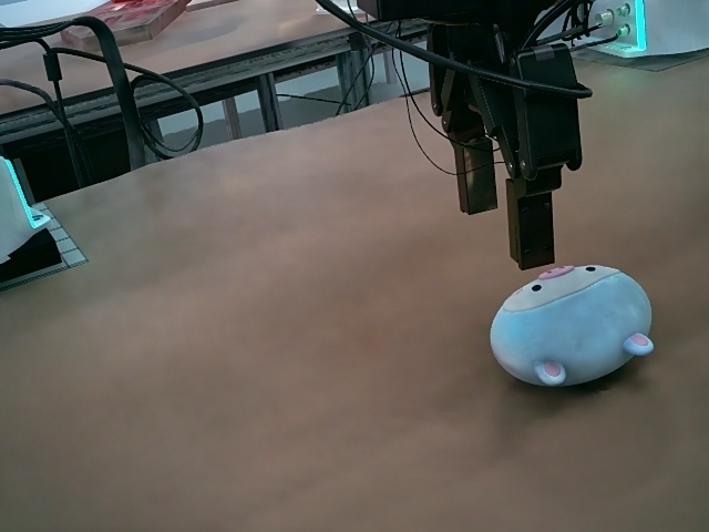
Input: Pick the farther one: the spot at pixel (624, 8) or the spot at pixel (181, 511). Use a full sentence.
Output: Between the spot at pixel (624, 8) and the spot at pixel (181, 511), the one lying at greater depth is the spot at pixel (624, 8).
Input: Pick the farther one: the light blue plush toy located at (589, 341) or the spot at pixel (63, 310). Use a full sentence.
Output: Between the light blue plush toy located at (589, 341) and the spot at pixel (63, 310), the one lying at greater depth is the spot at pixel (63, 310).
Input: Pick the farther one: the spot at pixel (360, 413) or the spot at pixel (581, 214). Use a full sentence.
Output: Between the spot at pixel (360, 413) and the spot at pixel (581, 214), the one lying at greater depth is the spot at pixel (581, 214).
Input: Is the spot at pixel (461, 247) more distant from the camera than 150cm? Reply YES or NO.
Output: NO.
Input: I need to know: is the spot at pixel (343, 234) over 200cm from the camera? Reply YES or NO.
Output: NO.
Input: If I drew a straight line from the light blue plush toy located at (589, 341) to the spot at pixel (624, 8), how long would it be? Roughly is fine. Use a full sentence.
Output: The actual distance between the light blue plush toy located at (589, 341) and the spot at pixel (624, 8) is close to 88cm.
